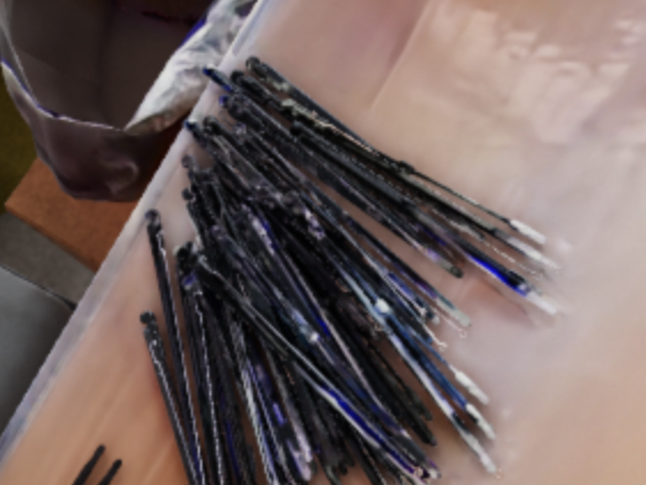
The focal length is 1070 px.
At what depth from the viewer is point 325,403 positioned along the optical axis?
1.871ft

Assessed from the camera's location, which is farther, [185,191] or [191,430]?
[185,191]

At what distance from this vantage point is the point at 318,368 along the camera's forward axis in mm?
578

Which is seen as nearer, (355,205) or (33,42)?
(355,205)

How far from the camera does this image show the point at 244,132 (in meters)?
0.655

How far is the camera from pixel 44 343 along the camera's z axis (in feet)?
3.729

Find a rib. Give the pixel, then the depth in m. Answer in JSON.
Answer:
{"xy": [401, 205], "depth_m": 0.598}

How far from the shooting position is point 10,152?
1360 mm

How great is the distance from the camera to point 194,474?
578mm

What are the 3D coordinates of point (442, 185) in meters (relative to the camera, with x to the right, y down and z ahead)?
(0.066, -0.031, 0.598)

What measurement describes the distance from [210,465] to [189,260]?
0.117 meters

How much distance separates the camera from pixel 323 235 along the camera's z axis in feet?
1.961

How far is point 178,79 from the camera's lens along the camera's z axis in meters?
0.825

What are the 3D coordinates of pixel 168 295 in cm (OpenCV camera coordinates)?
(-9.0, 3.1, 62.3)

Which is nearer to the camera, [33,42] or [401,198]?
[401,198]

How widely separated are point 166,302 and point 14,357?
56.3 cm

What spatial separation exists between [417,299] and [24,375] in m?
0.667

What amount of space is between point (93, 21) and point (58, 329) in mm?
323
